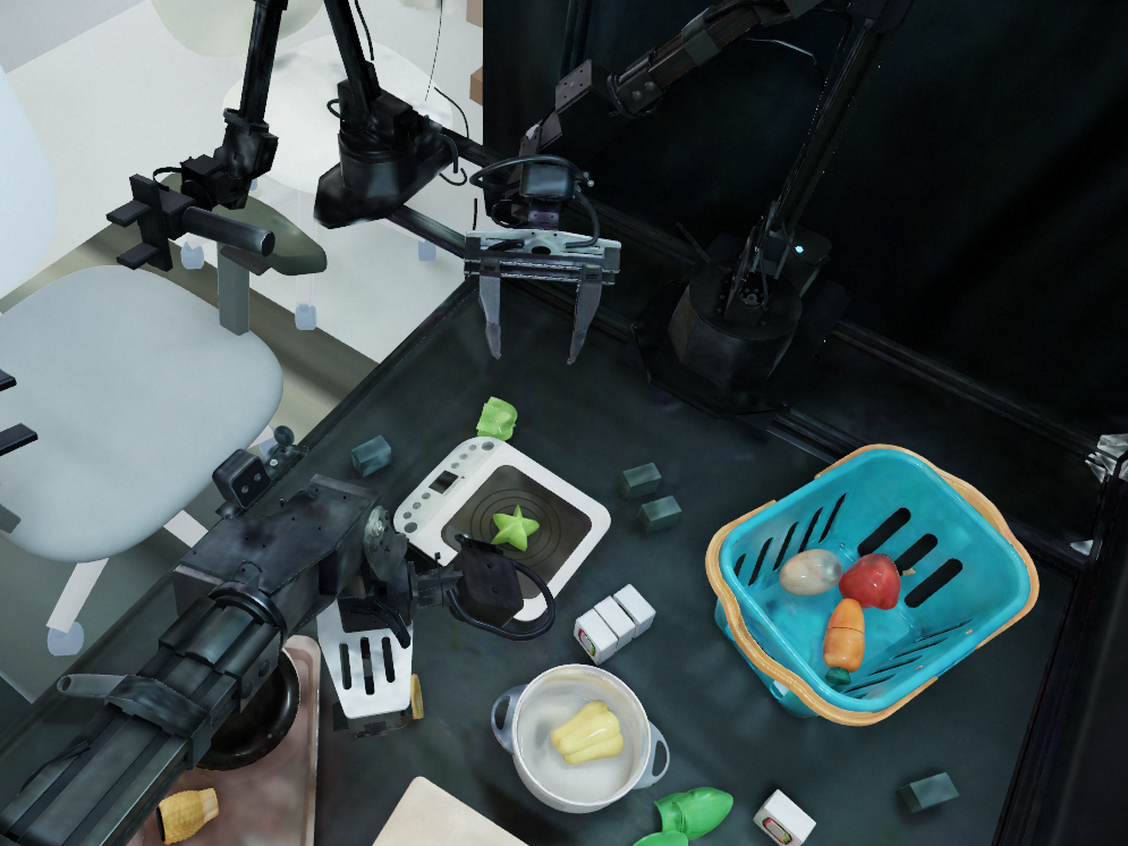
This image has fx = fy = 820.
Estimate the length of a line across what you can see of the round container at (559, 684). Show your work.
Physical size ≈ 11.6 cm
Edges: (541, 673), (617, 800)
Size in pixels = √((617 − 541)² + (800 − 673)²) = 148 px
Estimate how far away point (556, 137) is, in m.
0.796
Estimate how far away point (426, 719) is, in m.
0.731
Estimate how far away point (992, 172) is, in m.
0.819
